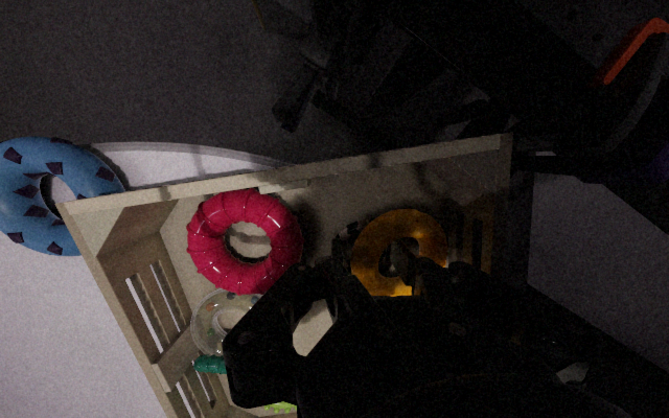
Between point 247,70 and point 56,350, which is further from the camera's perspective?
point 247,70

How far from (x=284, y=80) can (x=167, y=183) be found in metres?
1.16

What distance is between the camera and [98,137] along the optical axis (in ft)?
3.71

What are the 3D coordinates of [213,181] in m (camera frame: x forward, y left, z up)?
(0.117, 0.073, 0.017)

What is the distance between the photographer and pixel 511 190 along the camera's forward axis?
50.65 inches

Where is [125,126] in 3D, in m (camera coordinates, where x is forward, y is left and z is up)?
(1.120, 1.202, 0.473)

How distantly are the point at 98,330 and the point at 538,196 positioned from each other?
6.277ft

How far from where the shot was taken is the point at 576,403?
0.102 feet

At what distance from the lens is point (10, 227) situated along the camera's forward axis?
14.9 cm

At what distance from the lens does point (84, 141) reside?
113.3 cm

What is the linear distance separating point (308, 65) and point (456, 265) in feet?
0.69

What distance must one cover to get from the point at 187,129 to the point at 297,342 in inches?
54.08

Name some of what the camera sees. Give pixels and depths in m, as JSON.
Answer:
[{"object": "pinkish-red ring", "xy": [216, 264], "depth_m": 0.160}, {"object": "teal green ring", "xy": [202, 364], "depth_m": 0.171}]

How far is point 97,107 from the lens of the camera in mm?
1090

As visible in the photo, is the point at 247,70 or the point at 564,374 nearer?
the point at 564,374

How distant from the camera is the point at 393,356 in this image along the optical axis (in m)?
0.06

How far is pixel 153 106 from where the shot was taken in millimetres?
1097
